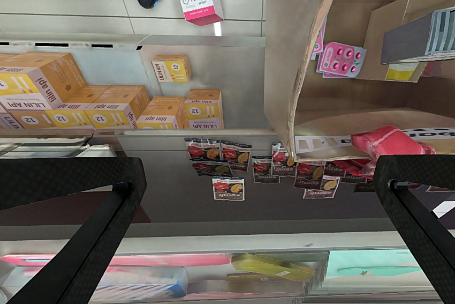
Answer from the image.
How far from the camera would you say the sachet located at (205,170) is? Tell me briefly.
That's 17.4 inches.
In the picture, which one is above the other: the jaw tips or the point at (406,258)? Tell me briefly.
In the picture, the jaw tips are above the point at (406,258).
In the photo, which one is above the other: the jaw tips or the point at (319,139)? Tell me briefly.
In the photo, the point at (319,139) is above the jaw tips.
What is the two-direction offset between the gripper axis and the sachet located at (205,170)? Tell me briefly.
Move 4.3 inches left and 6.0 inches down.
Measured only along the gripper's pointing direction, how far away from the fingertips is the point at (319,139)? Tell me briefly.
About 7.7 inches, forward only.
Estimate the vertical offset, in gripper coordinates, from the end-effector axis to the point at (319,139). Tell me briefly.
It's 1.6 inches down in the gripper's frame.
